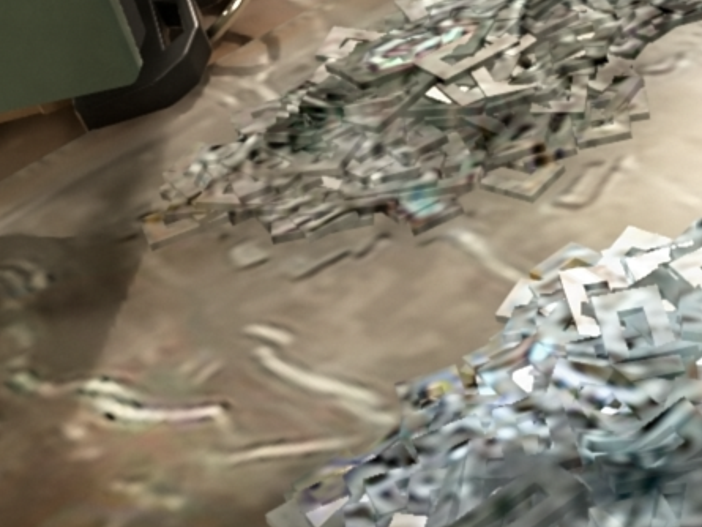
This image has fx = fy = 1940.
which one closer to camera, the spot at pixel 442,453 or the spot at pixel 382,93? The spot at pixel 442,453.
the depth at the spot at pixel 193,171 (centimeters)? 24.3 centimetres.
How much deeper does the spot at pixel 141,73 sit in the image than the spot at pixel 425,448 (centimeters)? 9.1 centimetres.
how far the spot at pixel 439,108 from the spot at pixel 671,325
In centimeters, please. 5.9 centimetres.
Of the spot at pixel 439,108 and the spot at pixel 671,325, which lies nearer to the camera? The spot at pixel 671,325.
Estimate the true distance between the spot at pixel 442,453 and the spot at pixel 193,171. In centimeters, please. 7.7 centimetres.
